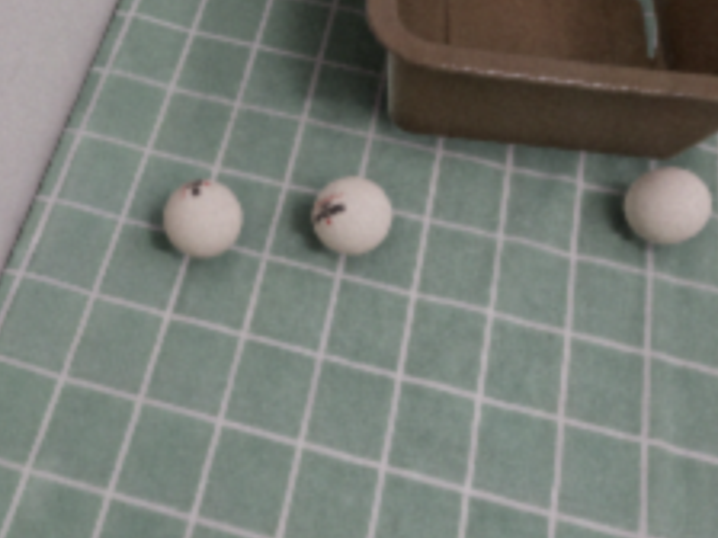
Question: The brown box at (463, 14) and the point at (100, 142): distance?
Answer: 0.244 meters

Question: Camera distance of the brown box at (463, 14)?
Answer: 0.591 meters

Question: Can you tell me whether the point at (264, 456) or the point at (100, 142) is closer to the camera?
Answer: the point at (264, 456)

Question: What's the camera's distance to the point at (639, 392)?
Answer: 0.482 meters

